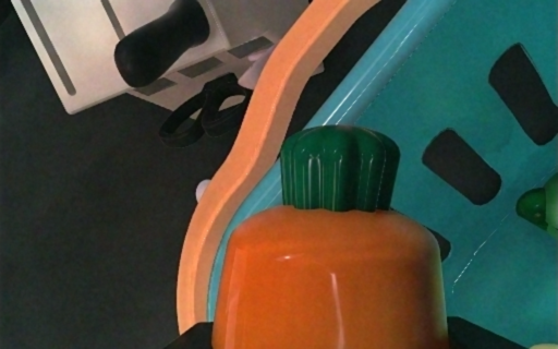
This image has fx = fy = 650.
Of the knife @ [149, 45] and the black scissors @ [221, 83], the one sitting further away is the black scissors.
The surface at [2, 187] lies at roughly 0.390 metres from the camera.
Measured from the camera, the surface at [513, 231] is 0.262 metres away.
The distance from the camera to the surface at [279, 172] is 0.166 metres.
